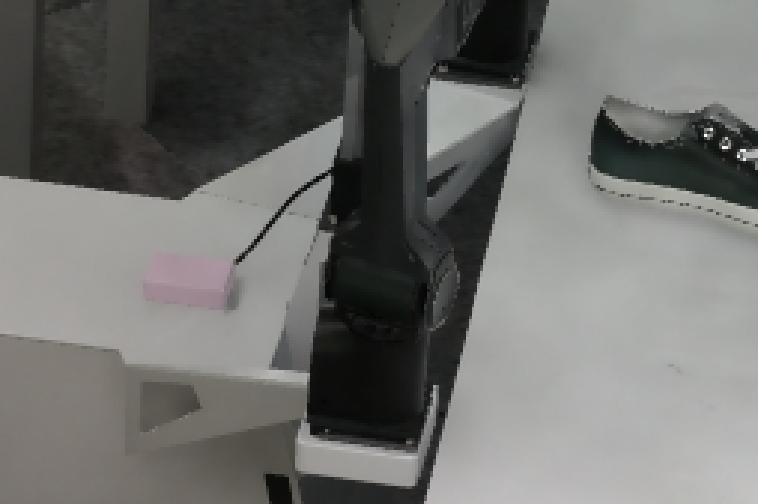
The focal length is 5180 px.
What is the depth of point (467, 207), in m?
5.973
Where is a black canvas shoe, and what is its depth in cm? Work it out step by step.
Location: (631, 162)
Edge pixels: (723, 223), (746, 125)
Apparent span = sqrt((746 - 723)**2 + (223 - 125)**2) = 101 px
Actual span ~ 8.9 cm
Depth = focal length * actual span / apparent span = 5180 * 8.9 / 101 = 456.5 cm
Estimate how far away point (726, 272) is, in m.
4.492
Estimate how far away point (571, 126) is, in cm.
468.2
